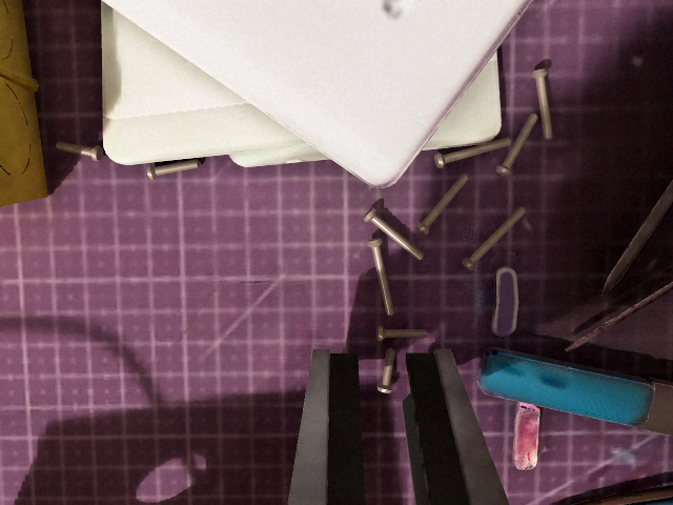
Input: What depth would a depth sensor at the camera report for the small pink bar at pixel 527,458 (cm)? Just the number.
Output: 17.4
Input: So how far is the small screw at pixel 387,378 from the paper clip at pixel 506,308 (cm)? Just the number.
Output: 4.1
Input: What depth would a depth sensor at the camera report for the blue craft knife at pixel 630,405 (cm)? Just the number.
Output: 16.7
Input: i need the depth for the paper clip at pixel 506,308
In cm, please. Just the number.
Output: 17.0
